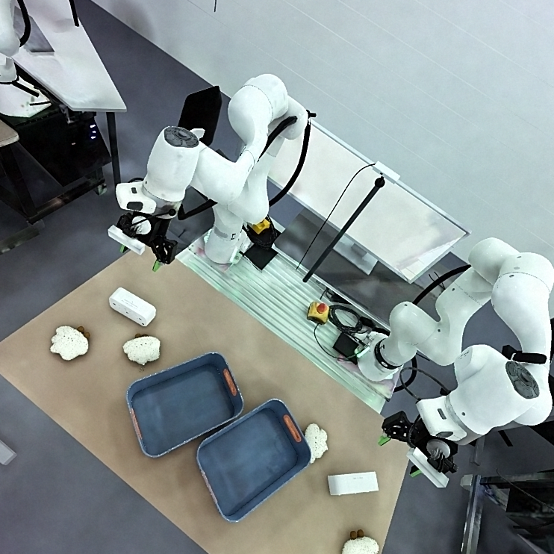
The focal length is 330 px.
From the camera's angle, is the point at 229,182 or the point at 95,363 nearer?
the point at 229,182

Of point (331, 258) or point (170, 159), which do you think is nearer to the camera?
point (170, 159)

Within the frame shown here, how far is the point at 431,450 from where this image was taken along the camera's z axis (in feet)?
2.075

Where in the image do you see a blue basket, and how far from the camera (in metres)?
(222,460), 0.923 metres

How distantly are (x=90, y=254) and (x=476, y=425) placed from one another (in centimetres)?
218.0

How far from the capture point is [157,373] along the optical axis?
35.91 inches

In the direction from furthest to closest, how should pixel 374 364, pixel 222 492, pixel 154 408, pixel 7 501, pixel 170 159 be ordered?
1. pixel 7 501
2. pixel 374 364
3. pixel 154 408
4. pixel 222 492
5. pixel 170 159

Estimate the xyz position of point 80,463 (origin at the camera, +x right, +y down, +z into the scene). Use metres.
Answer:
(-0.906, 0.858, 1.529)

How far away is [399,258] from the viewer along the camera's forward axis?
1.518 m

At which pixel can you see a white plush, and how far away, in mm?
(71, 349), 936 mm

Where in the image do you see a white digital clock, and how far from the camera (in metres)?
[123, 300], 1.017 metres

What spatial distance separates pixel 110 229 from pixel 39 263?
167.0 cm

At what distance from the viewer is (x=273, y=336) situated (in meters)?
1.187

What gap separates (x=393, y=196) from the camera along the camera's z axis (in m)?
1.353

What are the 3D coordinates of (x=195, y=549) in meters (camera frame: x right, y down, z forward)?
(-0.368, 1.226, 1.494)

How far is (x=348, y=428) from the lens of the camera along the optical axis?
1090 mm

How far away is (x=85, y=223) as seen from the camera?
2195mm

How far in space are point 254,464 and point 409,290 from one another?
3.677 ft

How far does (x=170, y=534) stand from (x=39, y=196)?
2.137 meters

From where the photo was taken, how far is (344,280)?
1.557m
